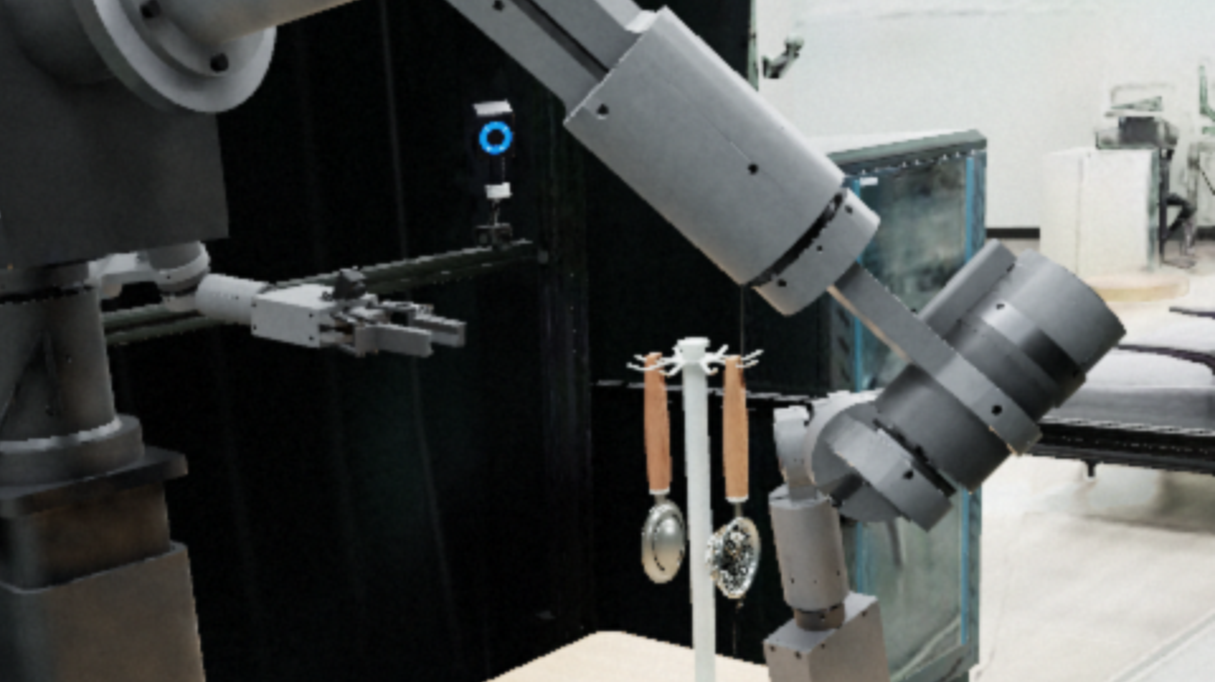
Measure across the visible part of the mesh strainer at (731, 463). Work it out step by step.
True size: about 21.0 cm
Edges: (731, 355), (731, 598)
Size in the image = 598 - 355 = 243 px
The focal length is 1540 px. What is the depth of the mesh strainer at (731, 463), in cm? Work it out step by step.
Depth = focal length * true size / size in the image = 1540 * 21.0 / 243 = 133.1 cm
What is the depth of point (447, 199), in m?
2.72
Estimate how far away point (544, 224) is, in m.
2.56
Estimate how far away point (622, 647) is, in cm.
180.8
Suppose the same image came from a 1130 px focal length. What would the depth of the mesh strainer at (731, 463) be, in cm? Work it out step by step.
Depth = focal length * true size / size in the image = 1130 * 21.0 / 243 = 97.7 cm
